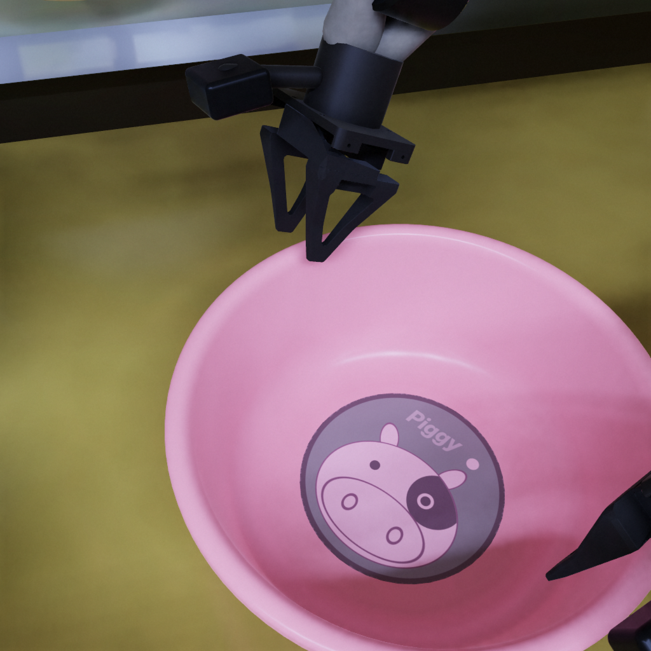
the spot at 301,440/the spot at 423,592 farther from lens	The spot at 301,440
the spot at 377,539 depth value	49.2 centimeters
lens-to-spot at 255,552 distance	46.4 centimeters
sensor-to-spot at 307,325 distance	54.9 centimeters
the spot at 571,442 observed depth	51.4 centimeters
